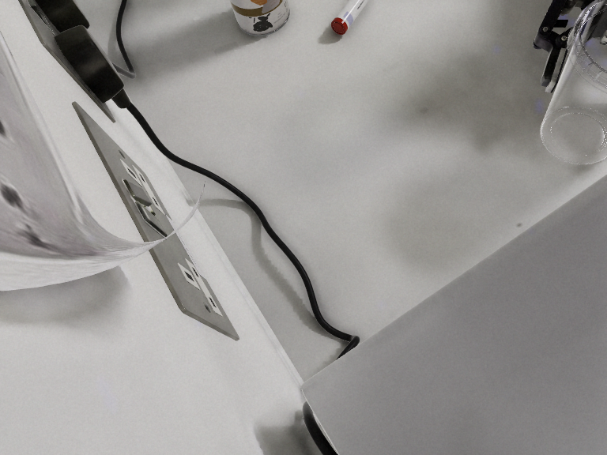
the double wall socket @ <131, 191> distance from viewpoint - 24 centimeters
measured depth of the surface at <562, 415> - 15 centimeters
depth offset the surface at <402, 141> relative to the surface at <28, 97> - 32 centimeters
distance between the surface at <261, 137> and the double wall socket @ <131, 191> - 31 centimeters
